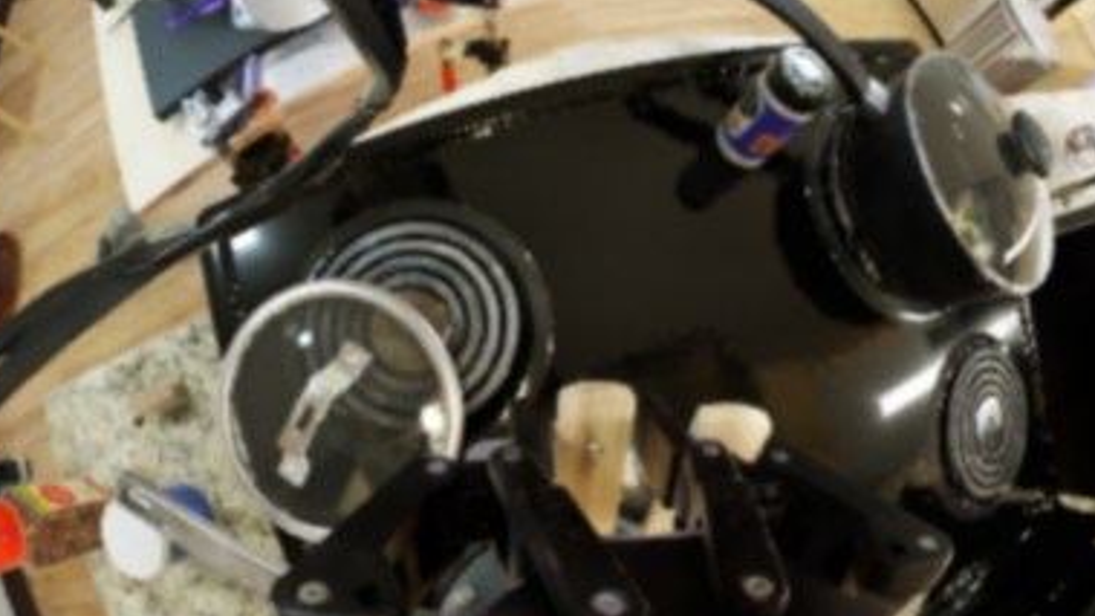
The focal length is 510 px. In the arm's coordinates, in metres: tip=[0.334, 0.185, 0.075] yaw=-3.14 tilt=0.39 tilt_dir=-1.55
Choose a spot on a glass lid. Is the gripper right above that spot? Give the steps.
Glass lid: at (980, 166)
Going straight down, the gripper lands at: (541, 409)
Offset right in the image ≈ 0.309 m
Offset up in the image ≈ 0.160 m
Image right, in the arm's axes = (cos(yaw), sin(yaw)) = (cos(-3.14), sin(-3.14)) = (-1.000, -0.002)
Image up, in the arm's axes = (-sin(yaw), cos(yaw)) = (0.002, -1.000)
Move = offset right × image right + offset up × image up = 0.309 × (-1.000, -0.002) + 0.160 × (0.002, -1.000) = (-0.309, -0.161) m
Target = tip + move = (0.334, 0.185) + (-0.309, -0.161) = (0.025, 0.024) m
Distance to move = √((-0.309)² + (-0.161)²) = 0.348 m
Lined up (within 0.02 m)? 0.348 ≥ 0.02, so no
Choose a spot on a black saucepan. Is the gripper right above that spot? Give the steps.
Black saucepan: at (928, 241)
Going straight down, the gripper lands at: (541, 409)
Offset right in the image ≈ 0.278 m
Offset up in the image ≈ 0.111 m
Image right, in the arm's axes = (cos(yaw), sin(yaw)) = (cos(-3.14), sin(-3.14)) = (-1.000, -0.002)
Image up, in the arm's axes = (-sin(yaw), cos(yaw)) = (0.002, -1.000)
Move = offset right × image right + offset up × image up = 0.278 × (-1.000, -0.002) + 0.111 × (0.002, -1.000) = (-0.278, -0.112) m
Target = tip + move = (0.334, 0.185) + (-0.278, -0.112) = (0.056, 0.073) m
Distance to move = √((-0.278)² + (-0.112)²) = 0.300 m
Lined up (within 0.02 m)? 0.300 ≥ 0.02, so no
